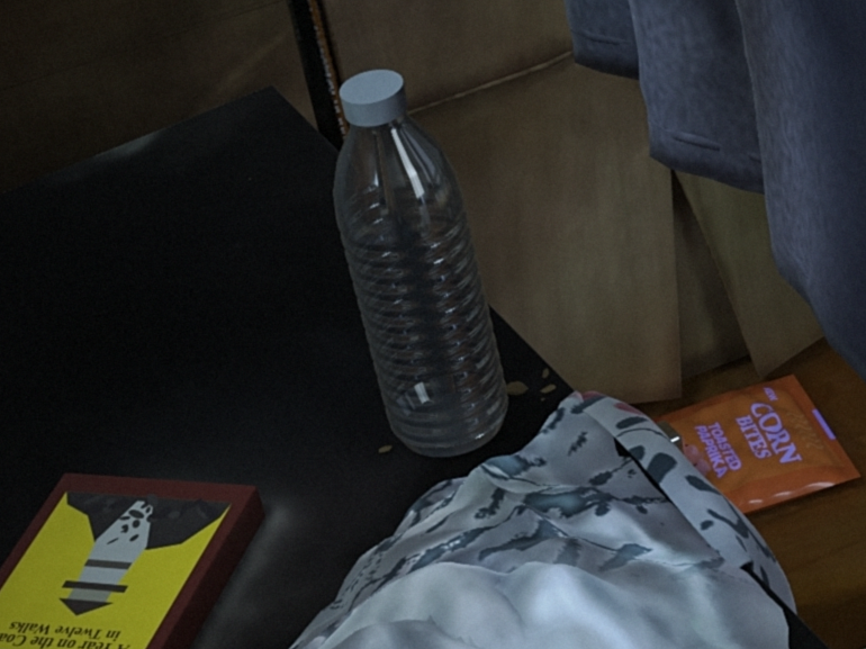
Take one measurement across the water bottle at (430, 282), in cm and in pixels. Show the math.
Physical size ≈ 6.0 cm
Edge pixels: (357, 300), (480, 270)
Apparent size = √((480 - 357)² + (300 - 270)²) = 127 px
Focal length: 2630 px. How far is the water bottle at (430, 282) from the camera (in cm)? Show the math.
Depth = focal length · physical size / apparent size = 2630 · 6.0 / 127 = 124.3 cm
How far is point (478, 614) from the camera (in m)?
1.084
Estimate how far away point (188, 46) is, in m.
1.729
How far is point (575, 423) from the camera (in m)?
1.284
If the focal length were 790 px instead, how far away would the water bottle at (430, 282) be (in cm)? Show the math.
Depth = focal length · physical size / apparent size = 790 · 6.0 / 127 = 37.3 cm
